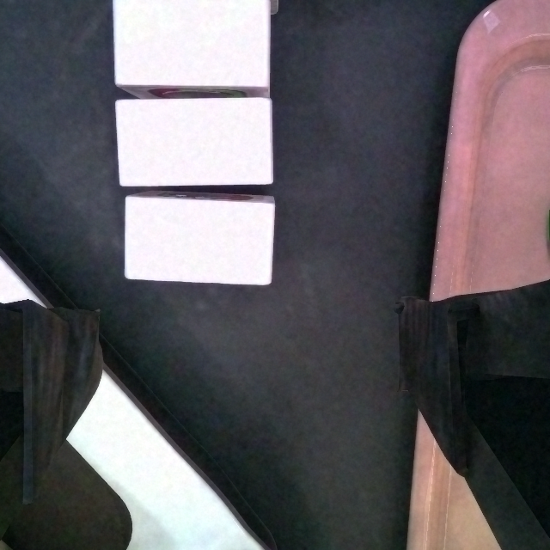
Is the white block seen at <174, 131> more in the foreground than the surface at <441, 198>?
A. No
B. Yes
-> B
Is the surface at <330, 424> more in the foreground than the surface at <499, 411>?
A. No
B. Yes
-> A
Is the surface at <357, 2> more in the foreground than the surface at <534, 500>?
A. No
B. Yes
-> A
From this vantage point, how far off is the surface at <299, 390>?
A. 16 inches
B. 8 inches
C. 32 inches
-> B
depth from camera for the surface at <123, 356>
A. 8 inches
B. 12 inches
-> A
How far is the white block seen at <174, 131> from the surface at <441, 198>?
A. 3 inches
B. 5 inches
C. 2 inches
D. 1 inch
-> A
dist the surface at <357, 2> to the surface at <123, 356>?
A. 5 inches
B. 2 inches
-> A
